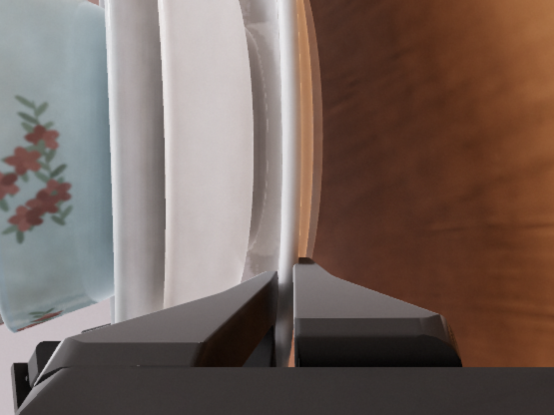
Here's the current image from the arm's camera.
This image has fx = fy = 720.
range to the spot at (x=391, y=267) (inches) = 10.2
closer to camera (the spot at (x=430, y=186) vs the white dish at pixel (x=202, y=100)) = white dish at pixel (x=202, y=100)
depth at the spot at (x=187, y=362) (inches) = 3.3
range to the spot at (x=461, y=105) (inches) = 7.8
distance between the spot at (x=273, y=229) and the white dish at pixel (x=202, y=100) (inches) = 1.9
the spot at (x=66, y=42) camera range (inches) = 8.1
